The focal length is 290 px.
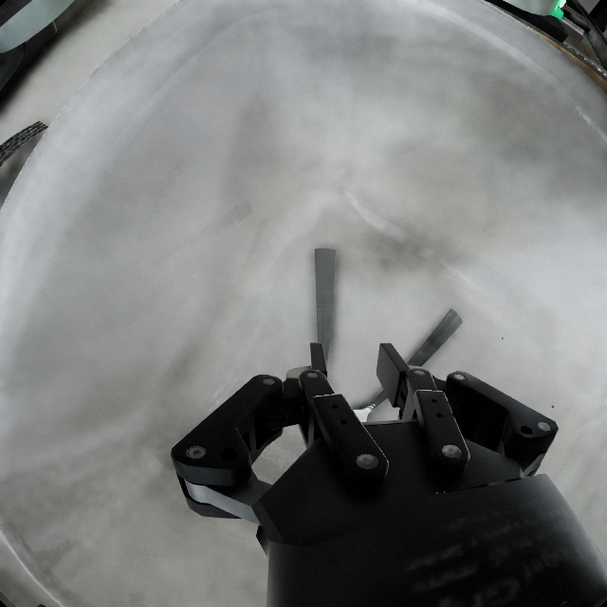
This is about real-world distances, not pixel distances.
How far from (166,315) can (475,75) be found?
0.225 meters

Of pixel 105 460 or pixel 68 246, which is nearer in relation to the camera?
pixel 68 246

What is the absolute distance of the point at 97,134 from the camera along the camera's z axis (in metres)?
0.072

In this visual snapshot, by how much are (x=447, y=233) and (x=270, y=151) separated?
165 millimetres

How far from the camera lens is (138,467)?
8.21 inches

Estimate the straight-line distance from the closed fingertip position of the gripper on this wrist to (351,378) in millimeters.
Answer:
95

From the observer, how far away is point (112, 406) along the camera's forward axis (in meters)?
0.162

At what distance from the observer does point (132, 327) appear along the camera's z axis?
148mm

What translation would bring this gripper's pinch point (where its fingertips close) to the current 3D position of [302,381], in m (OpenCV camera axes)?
(-0.028, 0.000, -0.053)

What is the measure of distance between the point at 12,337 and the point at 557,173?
10.73 inches

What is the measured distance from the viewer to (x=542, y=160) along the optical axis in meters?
0.109

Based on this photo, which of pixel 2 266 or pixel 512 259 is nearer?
pixel 2 266

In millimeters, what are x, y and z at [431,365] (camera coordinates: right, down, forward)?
(121, 59, 255)

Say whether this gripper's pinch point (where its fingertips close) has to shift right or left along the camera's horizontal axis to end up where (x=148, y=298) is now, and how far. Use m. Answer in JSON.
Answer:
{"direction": "left", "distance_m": 0.115}

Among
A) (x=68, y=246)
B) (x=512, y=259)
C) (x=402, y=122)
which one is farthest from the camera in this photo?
(x=512, y=259)

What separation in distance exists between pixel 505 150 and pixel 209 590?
14.05 inches

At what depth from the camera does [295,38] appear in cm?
10.5

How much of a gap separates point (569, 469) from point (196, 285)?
1.571 feet

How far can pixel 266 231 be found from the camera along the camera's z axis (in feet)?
0.758

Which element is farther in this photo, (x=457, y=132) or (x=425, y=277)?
(x=425, y=277)

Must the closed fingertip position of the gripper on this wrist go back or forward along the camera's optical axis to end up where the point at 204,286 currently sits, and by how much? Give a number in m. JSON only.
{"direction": "forward", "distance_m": 0.030}

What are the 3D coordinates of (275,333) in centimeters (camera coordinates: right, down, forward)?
(-2.5, 2.7, 26.1)

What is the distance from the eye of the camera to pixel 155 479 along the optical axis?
0.215m

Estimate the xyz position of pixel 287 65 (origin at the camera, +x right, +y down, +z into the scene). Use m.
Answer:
(-0.008, -0.128, 0.121)

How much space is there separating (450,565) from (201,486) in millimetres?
70

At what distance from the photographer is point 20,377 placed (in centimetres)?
8.2

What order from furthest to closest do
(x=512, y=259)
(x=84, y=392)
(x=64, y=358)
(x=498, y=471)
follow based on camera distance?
1. (x=512, y=259)
2. (x=84, y=392)
3. (x=64, y=358)
4. (x=498, y=471)
